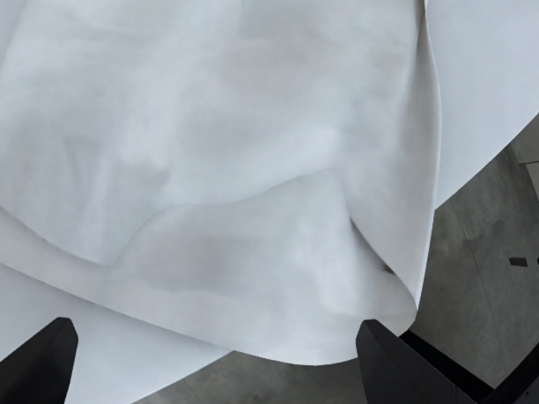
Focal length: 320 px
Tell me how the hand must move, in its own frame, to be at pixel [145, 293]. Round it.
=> Left 4 cm, down 3 cm, forward 6 cm
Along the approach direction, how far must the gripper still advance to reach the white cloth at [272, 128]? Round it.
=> About 8 cm
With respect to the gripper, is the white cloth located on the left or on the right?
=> Right
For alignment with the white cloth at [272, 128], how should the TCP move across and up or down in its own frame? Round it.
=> Right 2 cm, up 4 cm
